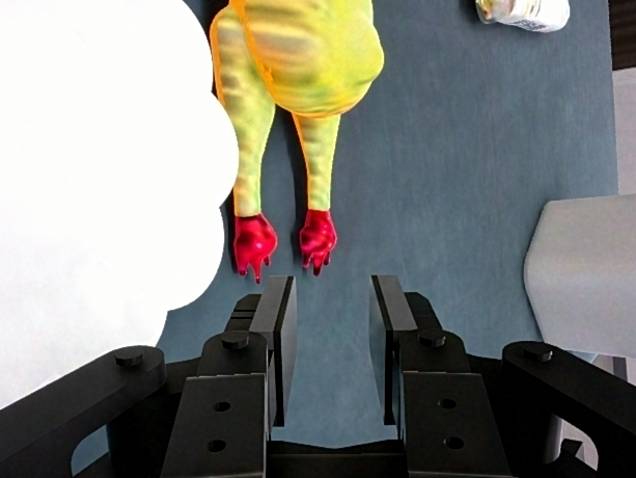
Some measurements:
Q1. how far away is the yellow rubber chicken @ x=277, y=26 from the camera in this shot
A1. The distance between the lens and the yellow rubber chicken @ x=277, y=26 is 24.5 centimeters.

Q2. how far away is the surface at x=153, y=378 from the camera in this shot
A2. The distance between the lens and the surface at x=153, y=378 is 10.6 centimeters.

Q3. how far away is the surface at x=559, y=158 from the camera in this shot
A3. The distance between the lens and the surface at x=559, y=158 is 69.3 centimeters.

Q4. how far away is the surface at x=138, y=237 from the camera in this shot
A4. The distance between the lens and the surface at x=138, y=237 is 23.6 centimeters.

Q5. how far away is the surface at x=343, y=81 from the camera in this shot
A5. The distance between the lens and the surface at x=343, y=81 is 25.1 centimeters.

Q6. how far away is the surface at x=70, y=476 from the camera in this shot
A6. The distance between the lens and the surface at x=70, y=476 is 9.2 centimeters.

